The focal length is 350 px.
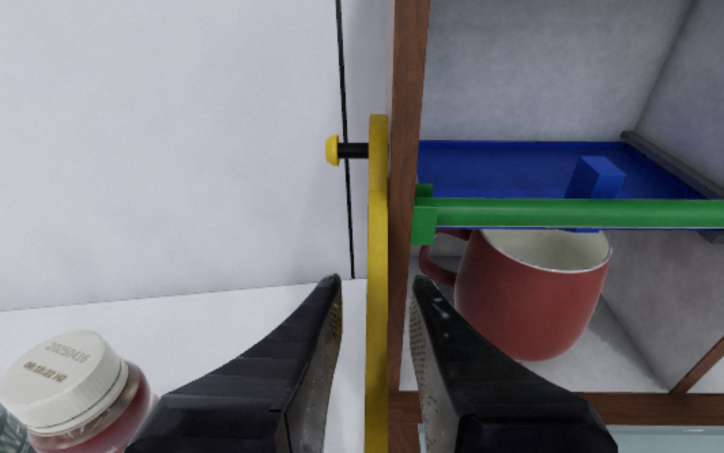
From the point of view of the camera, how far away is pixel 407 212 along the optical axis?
0.462ft

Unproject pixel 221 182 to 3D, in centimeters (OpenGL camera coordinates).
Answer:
(-12.2, 3.8, -31.2)

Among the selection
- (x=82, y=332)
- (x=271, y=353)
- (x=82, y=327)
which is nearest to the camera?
(x=271, y=353)

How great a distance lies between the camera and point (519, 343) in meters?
0.21

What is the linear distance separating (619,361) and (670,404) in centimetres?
3.4

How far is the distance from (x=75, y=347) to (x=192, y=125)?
0.19 meters

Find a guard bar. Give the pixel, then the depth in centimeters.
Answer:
[580,216], 14.3 centimeters

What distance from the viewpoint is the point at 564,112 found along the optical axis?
0.803 feet

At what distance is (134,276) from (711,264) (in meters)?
0.46

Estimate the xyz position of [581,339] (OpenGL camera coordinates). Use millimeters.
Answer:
(164, -84, -249)

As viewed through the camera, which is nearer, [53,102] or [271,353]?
[271,353]

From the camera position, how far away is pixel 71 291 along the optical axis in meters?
0.37

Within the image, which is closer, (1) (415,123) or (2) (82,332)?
(1) (415,123)

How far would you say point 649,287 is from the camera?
23.1 cm

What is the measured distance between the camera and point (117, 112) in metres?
0.27

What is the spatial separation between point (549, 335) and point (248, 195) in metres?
0.26

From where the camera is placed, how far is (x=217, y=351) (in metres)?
0.32

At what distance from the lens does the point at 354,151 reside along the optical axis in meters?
0.15
